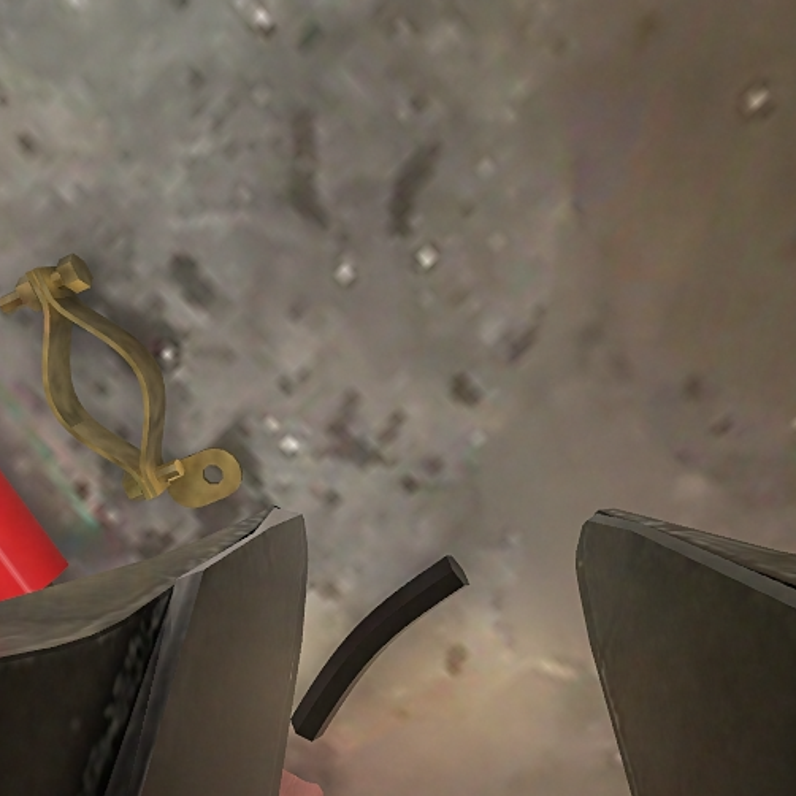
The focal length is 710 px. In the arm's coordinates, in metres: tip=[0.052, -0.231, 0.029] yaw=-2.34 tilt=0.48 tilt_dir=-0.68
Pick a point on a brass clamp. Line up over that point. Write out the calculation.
Brass clamp: at (149, 474)
Going straight down, the gripper lands at: (432, 385)
Gap right in the picture ≈ -0.075 m
Gap up in the picture ≈ -0.022 m
Picture right, in the arm's axes = (cos(yaw), sin(yaw)) = (cos(-2.34), sin(-2.34)) = (-0.696, -0.718)
Picture up, in the arm's axes = (-sin(yaw), cos(yaw)) = (0.718, -0.696)
Move = gap right × picture right + gap up × picture up = -0.075 × (-0.696, -0.718) + (-0.022) × (0.718, -0.696) = (0.036, 0.069) m
Goal = tip + move = (0.052, -0.231) + (0.036, 0.069) = (0.088, -0.162) m
Length of the move = √(0.036² + 0.069²) = 0.078 m
Lined up before moving (within 0.02 m)? 0.078 ≥ 0.02, so no
